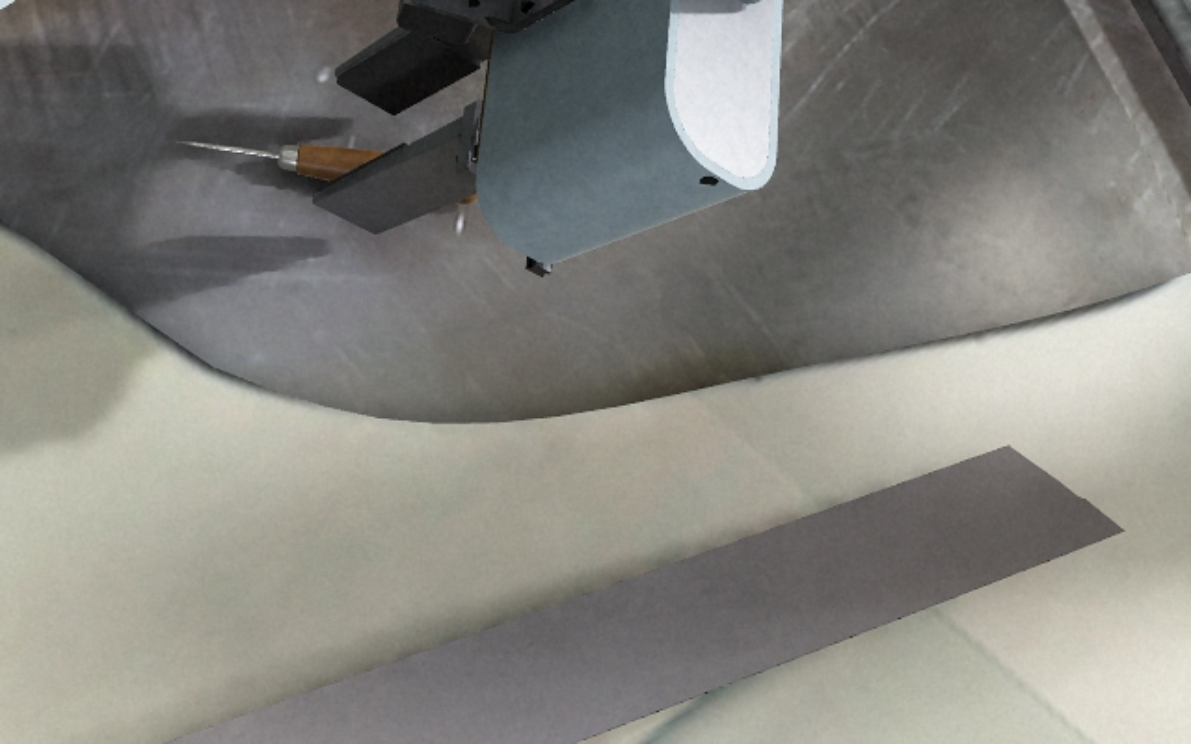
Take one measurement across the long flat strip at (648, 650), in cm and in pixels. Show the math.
Real size ≈ 4.7 cm
Edge pixels: (624, 580), (669, 707)
Size in pixels = √((669 - 624)² + (707 - 580)²) = 135 px
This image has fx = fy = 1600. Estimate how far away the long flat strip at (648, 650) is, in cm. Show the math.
Depth = focal length × real size / size in pixels = 1600 × 4.7 / 135 = 55.7 cm
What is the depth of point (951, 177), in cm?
67.2
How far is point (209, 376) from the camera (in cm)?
57.3
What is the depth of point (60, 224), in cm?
59.1
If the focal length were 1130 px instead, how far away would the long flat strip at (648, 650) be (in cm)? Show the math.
Depth = focal length × real size / size in pixels = 1130 × 4.7 / 135 = 39.3 cm
